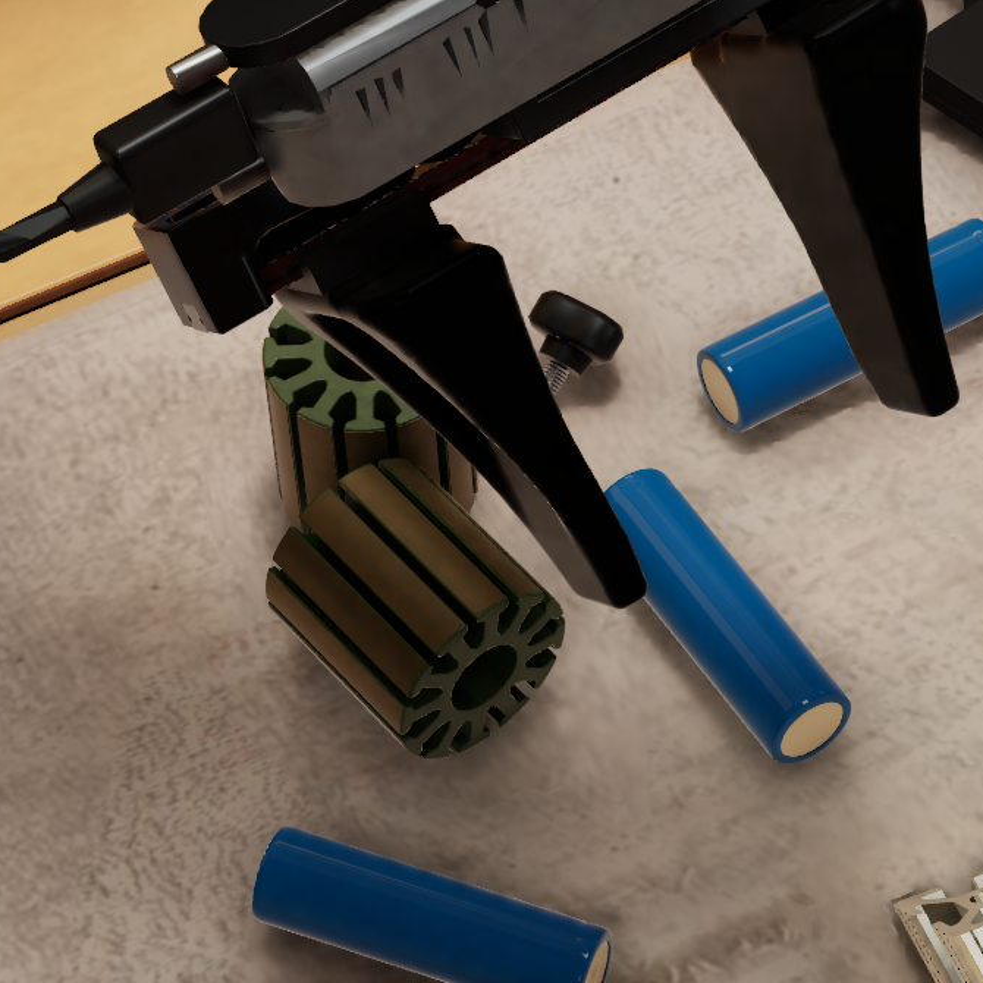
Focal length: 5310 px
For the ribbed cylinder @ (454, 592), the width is 39 millimetres.
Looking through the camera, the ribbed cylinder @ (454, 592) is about 990 millimetres away.
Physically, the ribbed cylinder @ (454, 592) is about 57 millimetres in length.
